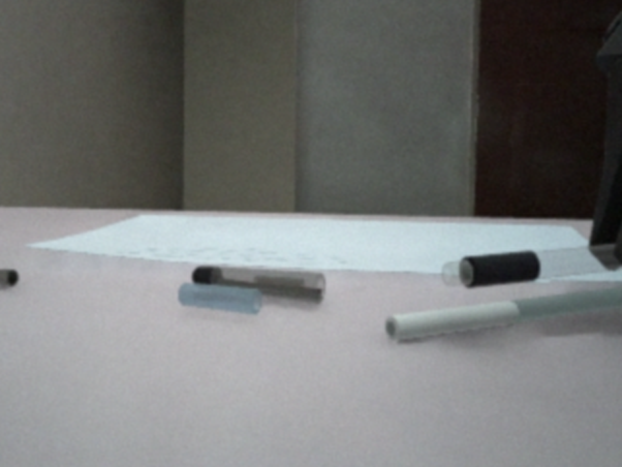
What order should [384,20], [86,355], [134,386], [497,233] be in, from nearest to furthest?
[134,386], [86,355], [497,233], [384,20]

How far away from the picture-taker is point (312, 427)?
23.5 cm

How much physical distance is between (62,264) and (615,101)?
0.915 feet

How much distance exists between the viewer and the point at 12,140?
6.669 feet

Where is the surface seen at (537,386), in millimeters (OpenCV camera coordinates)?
(66, 45, 273)

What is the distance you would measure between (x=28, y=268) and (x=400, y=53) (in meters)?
0.497

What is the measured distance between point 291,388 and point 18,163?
1.933 meters

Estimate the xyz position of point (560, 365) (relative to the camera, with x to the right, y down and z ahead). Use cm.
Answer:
(7.9, 4.2, 29.6)

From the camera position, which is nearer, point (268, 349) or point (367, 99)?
point (268, 349)

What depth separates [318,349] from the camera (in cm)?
31.0

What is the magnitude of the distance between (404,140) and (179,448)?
2.214 ft

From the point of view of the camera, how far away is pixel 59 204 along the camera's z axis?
2314 millimetres

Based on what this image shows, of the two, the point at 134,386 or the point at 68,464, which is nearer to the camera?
the point at 68,464

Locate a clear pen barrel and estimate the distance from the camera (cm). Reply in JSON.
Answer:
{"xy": [574, 264], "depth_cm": 32.8}

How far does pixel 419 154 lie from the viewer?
0.867 metres

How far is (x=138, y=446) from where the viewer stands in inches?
8.60

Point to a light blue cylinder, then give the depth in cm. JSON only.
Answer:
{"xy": [200, 297], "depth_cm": 35.8}

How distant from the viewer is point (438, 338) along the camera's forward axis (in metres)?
0.328

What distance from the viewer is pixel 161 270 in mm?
456
